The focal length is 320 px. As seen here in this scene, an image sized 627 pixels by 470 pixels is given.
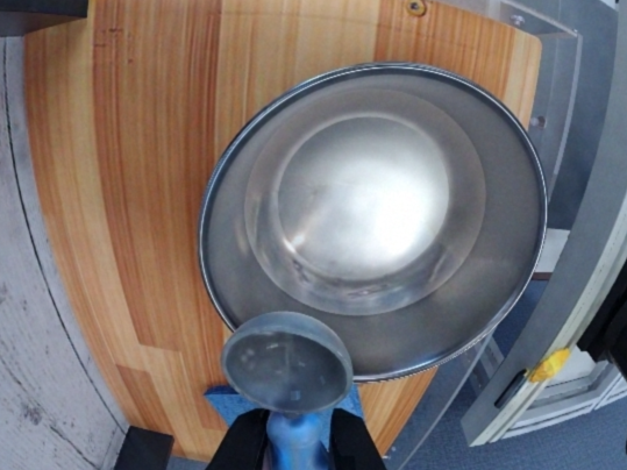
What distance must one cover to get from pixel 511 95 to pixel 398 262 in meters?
0.096

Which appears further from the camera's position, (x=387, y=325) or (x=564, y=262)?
(x=564, y=262)

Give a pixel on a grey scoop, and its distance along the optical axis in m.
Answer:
(283, 364), 0.099 m

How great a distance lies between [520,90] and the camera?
115mm

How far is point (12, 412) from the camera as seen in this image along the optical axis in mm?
102

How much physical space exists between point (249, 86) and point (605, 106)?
49.0 centimetres

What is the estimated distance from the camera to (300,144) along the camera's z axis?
0.128 m

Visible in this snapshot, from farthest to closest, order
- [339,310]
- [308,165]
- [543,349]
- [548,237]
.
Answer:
[548,237]
[543,349]
[339,310]
[308,165]

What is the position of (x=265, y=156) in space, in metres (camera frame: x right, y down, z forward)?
(-0.018, -0.030, 0.122)

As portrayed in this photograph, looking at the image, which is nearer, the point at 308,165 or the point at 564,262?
the point at 308,165

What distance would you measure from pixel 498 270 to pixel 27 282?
0.234 metres

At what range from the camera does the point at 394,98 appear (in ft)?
0.370

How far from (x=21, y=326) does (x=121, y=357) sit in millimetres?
84

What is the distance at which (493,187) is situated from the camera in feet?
0.380

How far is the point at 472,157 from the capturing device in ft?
0.393

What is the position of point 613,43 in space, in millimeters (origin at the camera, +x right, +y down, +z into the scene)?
(420, -262, 255)

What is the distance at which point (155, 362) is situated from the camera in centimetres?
19.4

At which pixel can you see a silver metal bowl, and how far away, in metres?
(385, 254), 0.153 metres

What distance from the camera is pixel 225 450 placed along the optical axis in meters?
0.085
